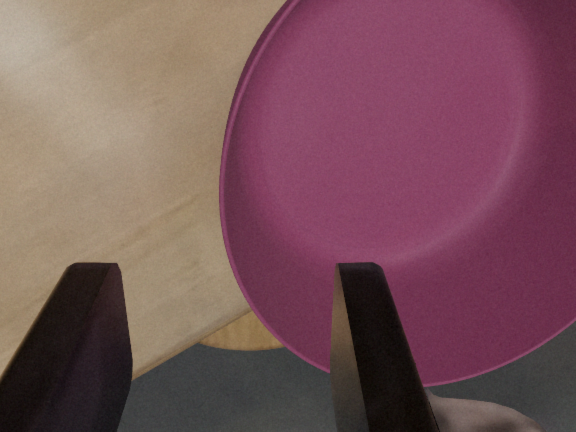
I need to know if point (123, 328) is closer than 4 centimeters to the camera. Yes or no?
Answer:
No.
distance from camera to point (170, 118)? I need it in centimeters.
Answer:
Approximately 17 centimeters.
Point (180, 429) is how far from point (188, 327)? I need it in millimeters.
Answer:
Approximately 1416 millimeters.
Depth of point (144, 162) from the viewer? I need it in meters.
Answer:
Approximately 0.17 meters.
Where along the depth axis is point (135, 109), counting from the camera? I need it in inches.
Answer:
Approximately 7 inches.
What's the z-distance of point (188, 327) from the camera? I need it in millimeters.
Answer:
Approximately 198 millimeters.
